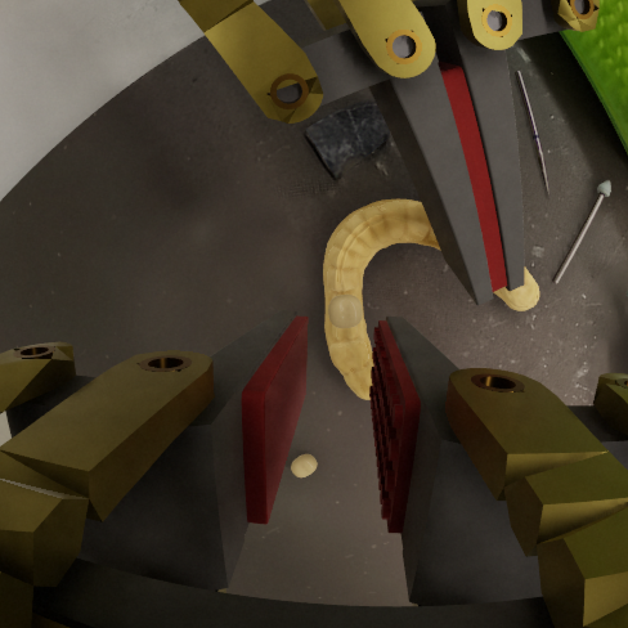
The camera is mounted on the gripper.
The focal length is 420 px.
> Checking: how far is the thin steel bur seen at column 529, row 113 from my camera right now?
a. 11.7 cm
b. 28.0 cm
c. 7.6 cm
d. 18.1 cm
a.
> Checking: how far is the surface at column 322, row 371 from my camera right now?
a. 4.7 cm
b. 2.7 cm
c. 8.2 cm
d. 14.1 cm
d.
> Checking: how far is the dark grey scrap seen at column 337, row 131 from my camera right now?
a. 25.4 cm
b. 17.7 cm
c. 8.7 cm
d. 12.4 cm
d.
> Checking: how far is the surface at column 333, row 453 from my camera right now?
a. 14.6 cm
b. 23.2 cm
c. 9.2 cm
a.
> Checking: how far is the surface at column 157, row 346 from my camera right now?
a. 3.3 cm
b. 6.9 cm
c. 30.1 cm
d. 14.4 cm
d.
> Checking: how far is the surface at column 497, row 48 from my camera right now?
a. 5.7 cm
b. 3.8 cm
a.
